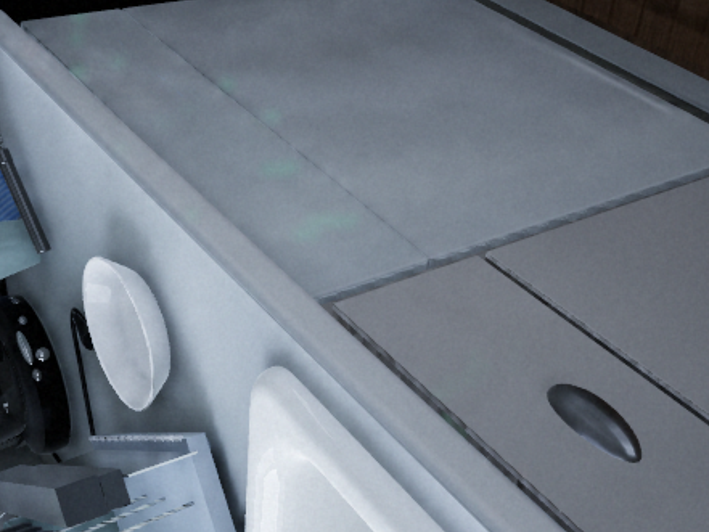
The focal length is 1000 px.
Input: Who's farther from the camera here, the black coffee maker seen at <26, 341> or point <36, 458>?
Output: point <36, 458>
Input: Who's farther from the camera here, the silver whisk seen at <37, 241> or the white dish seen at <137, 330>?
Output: silver whisk
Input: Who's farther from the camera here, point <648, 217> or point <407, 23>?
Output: point <407, 23>
